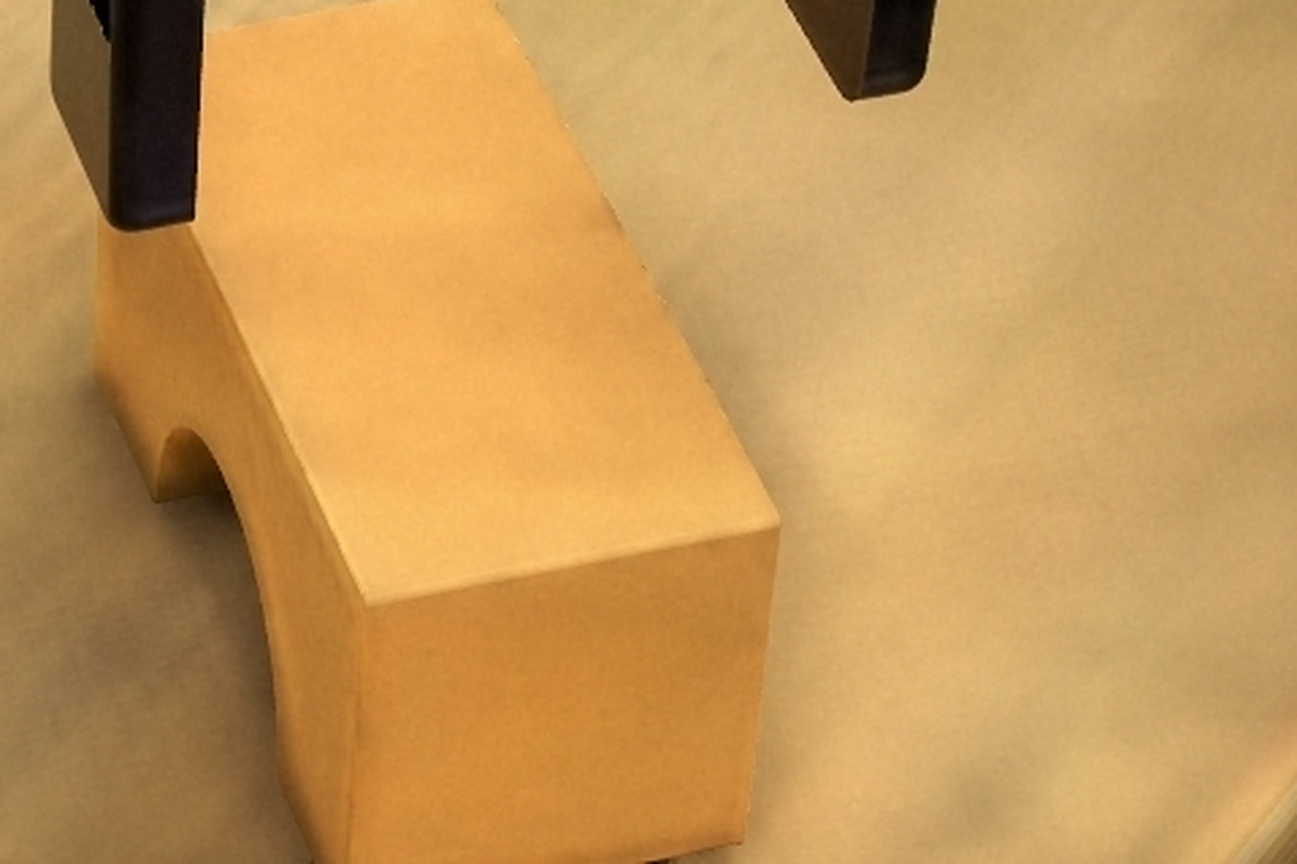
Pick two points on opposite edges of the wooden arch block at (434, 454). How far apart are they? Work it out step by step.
Real size: about 4.2 cm
Edge pixels: (246, 539), (684, 342)
Apparent size = sqrt((684 - 246)^2 + (539 - 342)^2) = 480 px
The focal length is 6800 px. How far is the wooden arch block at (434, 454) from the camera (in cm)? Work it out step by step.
Distance from the camera = focal length * real size / apparent size = 6800 * 4.2 / 480 = 59.5 cm
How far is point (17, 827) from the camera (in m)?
0.596
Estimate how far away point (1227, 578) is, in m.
0.629
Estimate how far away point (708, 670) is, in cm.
58.3
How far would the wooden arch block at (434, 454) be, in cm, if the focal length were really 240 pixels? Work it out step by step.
Distance from the camera = focal length * real size / apparent size = 240 * 4.2 / 480 = 2.1 cm
